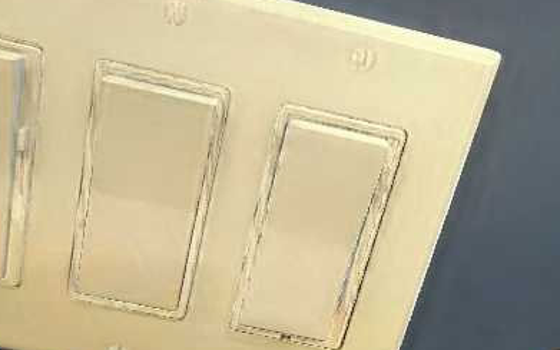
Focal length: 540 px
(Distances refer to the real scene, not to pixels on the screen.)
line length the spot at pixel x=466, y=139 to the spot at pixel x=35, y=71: 4.3 inches
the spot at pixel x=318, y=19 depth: 5.1 inches
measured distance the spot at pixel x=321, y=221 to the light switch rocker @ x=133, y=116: 2.1 inches
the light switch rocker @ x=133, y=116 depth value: 5.1 inches
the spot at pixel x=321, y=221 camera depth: 5.6 inches
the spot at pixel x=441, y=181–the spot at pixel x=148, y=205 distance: 3.0 inches
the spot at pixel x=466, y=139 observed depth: 5.4 inches
